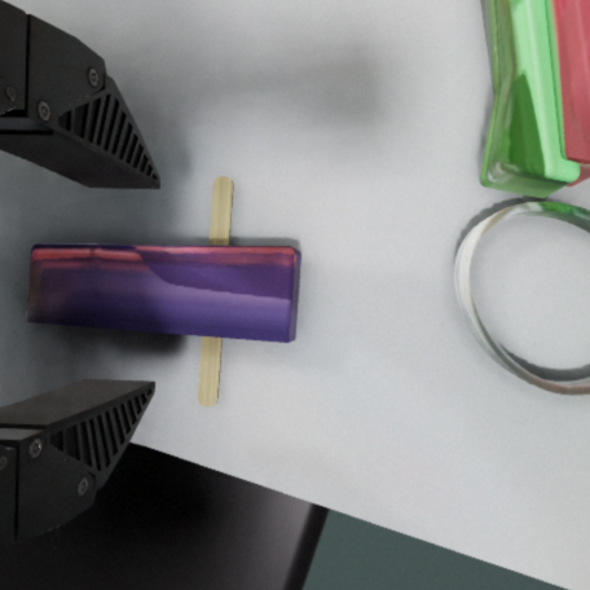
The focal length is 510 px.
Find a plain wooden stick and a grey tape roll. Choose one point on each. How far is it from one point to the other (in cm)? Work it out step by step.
Plain wooden stick: at (208, 355), depth: about 24.4 cm
Grey tape roll: at (589, 221), depth: about 22.5 cm
Offset in the image plane: about 18.2 cm
Depth offset = 24.4 - 22.5 = 1.9 cm
Distance = sqrt(offset in the image plane^2 + depth offset^2) = sqrt(18.2^2 + 1.9^2) = 18.3 cm
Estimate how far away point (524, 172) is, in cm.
20.8
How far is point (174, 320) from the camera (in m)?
0.225
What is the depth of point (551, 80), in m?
0.206
